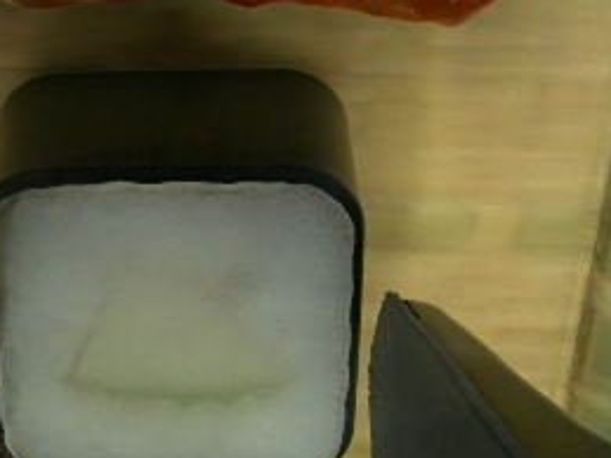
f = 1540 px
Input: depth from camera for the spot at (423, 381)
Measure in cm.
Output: 13.4
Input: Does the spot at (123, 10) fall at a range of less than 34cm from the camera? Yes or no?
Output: Yes
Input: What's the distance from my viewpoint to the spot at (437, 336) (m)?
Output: 0.139
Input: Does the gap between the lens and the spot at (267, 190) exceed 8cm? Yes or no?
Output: Yes
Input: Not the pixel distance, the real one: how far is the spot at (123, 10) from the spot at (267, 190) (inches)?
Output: 1.2
